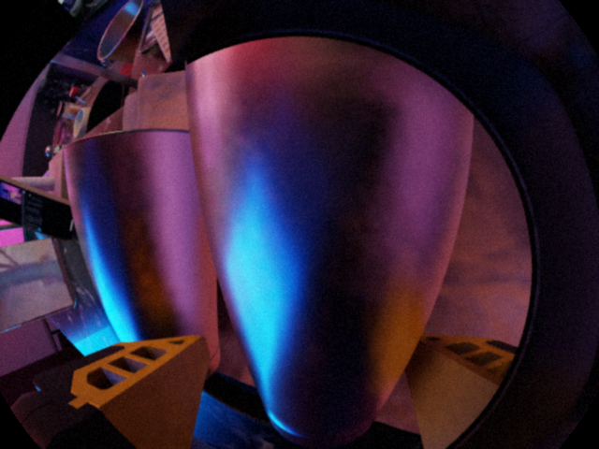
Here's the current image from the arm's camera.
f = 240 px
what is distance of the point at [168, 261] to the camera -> ~84 millimeters
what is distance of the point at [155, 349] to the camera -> ~65 millimeters
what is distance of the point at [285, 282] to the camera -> ~42 millimeters
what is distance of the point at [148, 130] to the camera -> ~66 millimeters
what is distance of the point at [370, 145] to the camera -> ~32 millimeters
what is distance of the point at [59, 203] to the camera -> ~196 millimeters
